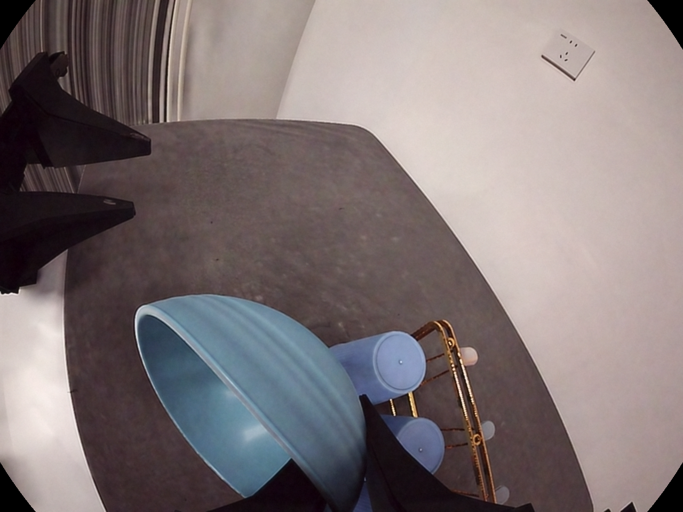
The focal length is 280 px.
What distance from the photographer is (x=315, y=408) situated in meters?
0.06

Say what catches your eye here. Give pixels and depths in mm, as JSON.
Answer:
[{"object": "gold wire cup rack", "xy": [500, 497], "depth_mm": 162}, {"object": "blue bowl", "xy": [265, 404], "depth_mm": 55}]

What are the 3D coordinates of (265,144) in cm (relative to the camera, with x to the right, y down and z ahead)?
(-17.6, -25.8, 58.3)

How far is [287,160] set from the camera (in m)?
0.57

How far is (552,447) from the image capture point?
36.5 cm

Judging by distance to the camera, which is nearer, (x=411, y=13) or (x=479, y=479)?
(x=479, y=479)

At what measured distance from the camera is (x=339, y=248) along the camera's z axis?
0.48m

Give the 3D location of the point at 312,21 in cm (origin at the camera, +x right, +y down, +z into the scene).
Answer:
(-13.6, -110.0, 95.2)

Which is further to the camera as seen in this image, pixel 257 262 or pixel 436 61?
pixel 436 61

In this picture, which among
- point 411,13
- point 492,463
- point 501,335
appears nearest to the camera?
point 492,463

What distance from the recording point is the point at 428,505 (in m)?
0.04

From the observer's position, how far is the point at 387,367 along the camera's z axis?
0.21 m

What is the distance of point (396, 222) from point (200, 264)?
0.40 metres

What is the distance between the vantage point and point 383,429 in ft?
0.28

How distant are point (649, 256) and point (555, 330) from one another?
10.20 inches

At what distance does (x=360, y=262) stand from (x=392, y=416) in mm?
292

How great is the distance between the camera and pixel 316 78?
1.02m

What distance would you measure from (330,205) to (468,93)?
425mm
